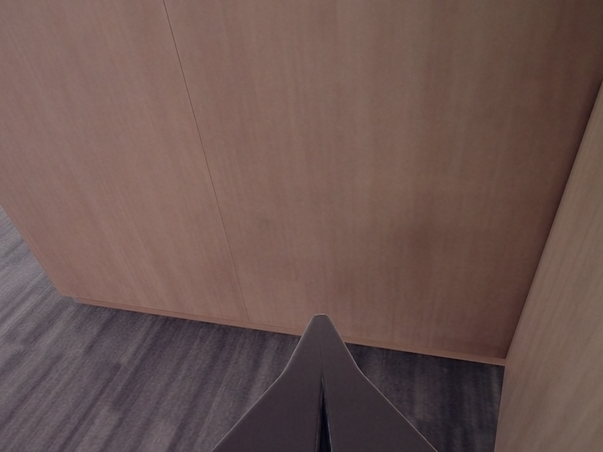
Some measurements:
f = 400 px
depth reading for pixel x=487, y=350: 64.3 cm
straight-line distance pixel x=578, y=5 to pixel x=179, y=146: 46.6 cm
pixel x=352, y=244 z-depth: 57.9 cm
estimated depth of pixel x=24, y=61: 52.9 cm
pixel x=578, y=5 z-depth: 35.0 cm
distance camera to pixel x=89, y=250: 74.6 cm
